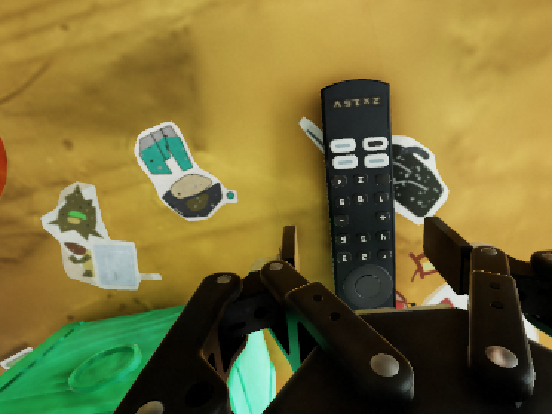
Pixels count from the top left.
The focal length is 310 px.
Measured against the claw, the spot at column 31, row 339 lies left.
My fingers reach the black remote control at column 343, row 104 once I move one centimetre left, seven centimetres up and one centimetre forward.
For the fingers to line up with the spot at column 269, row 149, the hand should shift five centimetres left.
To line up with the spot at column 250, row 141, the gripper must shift left.
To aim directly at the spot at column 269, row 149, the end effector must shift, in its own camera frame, up.
